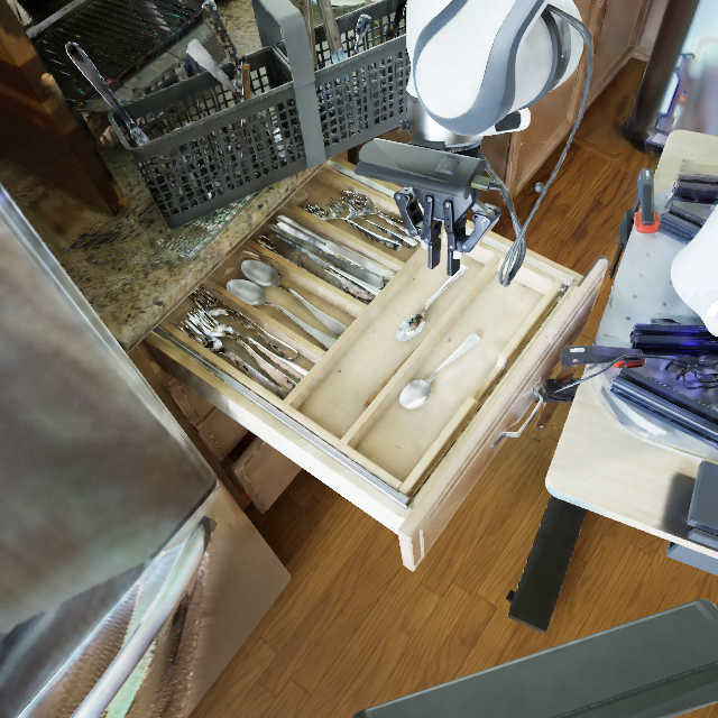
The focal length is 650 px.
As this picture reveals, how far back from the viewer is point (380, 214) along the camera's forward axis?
40.82 inches

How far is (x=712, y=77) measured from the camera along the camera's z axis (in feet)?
6.312

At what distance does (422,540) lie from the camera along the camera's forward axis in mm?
779

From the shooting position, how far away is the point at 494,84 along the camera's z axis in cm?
53.3

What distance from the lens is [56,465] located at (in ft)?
2.134

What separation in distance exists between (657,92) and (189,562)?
1991 mm

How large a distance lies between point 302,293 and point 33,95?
0.424 m

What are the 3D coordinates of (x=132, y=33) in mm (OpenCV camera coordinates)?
(-358, -516, 1034)

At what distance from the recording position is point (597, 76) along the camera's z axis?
208.8 cm

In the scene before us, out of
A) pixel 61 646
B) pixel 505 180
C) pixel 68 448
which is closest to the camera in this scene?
pixel 68 448

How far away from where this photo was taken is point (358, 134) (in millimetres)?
967

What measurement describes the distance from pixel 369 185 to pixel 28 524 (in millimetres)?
688

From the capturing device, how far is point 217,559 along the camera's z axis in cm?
108.8

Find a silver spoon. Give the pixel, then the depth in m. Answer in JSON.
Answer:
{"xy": [413, 397], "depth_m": 0.881}

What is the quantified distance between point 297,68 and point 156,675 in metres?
0.989

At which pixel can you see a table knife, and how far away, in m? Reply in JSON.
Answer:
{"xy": [369, 266], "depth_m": 0.991}

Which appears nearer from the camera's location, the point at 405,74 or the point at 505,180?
the point at 405,74

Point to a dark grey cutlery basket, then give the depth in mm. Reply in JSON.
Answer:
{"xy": [294, 89], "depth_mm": 848}

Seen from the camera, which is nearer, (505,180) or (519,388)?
(519,388)

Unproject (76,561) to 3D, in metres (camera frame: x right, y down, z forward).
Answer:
(-0.328, 0.235, 0.759)
